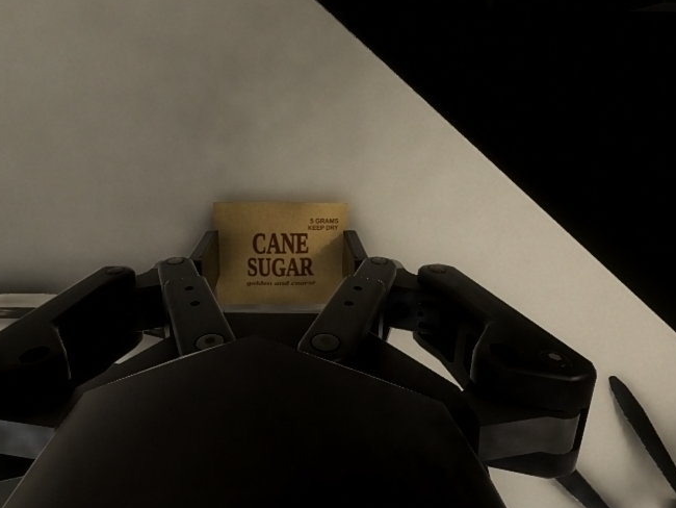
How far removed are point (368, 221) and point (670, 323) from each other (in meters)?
1.51

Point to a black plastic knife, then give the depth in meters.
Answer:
(577, 487), 0.249 meters

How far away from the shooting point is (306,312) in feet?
0.37

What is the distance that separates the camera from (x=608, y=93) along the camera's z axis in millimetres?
1040

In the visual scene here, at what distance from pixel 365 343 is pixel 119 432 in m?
0.07

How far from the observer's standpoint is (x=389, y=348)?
99mm

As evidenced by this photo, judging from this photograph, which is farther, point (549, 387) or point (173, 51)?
point (173, 51)

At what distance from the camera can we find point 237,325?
0.340ft

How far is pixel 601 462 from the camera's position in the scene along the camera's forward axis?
25.2 cm

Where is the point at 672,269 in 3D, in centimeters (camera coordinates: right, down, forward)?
(93.7, 2.8, 126.0)

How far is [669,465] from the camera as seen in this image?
9.53 inches

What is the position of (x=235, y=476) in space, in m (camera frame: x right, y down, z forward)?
(-0.009, 0.019, 0.036)

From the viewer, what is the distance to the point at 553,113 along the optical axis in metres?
1.04

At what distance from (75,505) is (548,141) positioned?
4.012ft

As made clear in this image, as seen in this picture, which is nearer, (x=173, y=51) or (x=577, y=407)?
(x=577, y=407)

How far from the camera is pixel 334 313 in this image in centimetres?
9.9

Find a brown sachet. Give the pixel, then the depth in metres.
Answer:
(307, 234), 0.175 metres

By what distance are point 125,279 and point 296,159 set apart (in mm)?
85

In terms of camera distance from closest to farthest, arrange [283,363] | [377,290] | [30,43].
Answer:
[283,363] < [377,290] < [30,43]
